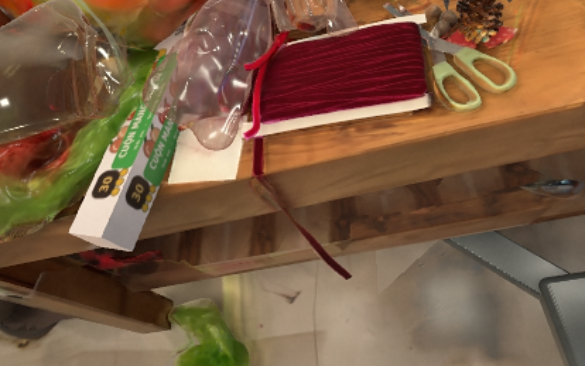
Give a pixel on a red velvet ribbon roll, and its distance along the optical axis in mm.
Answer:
[386, 64], 480 mm

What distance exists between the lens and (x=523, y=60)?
0.457 m

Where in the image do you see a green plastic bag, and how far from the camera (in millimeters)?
(208,362), 1176 millimeters

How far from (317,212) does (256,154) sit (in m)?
0.561

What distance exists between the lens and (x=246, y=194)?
21.56 inches

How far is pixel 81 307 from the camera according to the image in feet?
3.499

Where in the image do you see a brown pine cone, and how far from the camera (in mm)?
(486, 14), 458 mm

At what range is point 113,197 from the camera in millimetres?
487

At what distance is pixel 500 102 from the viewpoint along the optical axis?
0.441 metres

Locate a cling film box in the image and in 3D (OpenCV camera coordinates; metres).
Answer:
(133, 153), at (-0.191, -0.038, 0.510)

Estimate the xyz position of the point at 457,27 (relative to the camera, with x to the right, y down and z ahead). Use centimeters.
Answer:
(22.0, -20.7, 51.1)

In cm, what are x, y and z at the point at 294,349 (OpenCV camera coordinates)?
(1.2, 47.0, 119.6)

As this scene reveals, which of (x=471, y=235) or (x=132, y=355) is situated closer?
(x=471, y=235)

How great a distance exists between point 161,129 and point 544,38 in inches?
19.42

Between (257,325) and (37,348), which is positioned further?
(37,348)

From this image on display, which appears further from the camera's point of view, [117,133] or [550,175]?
[550,175]

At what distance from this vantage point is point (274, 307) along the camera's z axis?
1.272m

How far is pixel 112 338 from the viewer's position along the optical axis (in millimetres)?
1407

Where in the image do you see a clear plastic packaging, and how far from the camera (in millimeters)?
(212, 78), 491 millimeters

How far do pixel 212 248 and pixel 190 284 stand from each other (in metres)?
0.358

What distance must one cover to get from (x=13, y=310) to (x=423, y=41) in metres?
1.673

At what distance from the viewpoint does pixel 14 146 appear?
0.522 m
